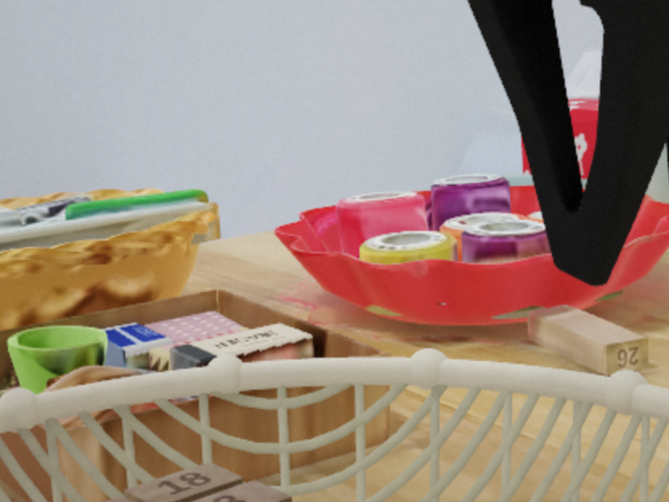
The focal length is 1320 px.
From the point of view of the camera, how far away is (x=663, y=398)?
0.998 ft

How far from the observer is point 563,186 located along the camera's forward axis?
0.900ft

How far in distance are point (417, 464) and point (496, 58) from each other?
11.3 centimetres

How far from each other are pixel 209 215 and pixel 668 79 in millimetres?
436

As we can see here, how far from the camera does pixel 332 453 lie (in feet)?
1.593

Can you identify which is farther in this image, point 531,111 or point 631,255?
point 631,255

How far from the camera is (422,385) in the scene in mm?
341

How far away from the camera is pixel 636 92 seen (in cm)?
24.0

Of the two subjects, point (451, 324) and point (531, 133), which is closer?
point (531, 133)

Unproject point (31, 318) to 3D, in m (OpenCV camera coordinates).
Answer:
(-0.137, 0.030, 0.601)

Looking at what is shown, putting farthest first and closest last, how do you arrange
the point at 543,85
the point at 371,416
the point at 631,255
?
the point at 631,255 > the point at 371,416 > the point at 543,85

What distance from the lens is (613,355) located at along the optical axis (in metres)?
0.553

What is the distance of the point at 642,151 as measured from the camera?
250mm

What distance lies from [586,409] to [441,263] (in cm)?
29.1

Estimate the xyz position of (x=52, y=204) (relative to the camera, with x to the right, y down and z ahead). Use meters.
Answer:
(-0.145, -0.024, 0.680)

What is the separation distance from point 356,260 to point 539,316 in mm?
89

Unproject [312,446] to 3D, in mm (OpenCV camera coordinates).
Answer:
(-6, 51, 343)

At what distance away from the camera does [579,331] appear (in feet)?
1.882

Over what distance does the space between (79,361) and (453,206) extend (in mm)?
276

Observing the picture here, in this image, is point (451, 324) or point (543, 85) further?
point (451, 324)

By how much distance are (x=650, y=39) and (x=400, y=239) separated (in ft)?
1.461

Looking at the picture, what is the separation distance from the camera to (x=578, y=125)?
2.941 feet

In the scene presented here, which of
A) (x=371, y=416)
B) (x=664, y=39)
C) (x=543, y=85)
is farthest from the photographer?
(x=371, y=416)
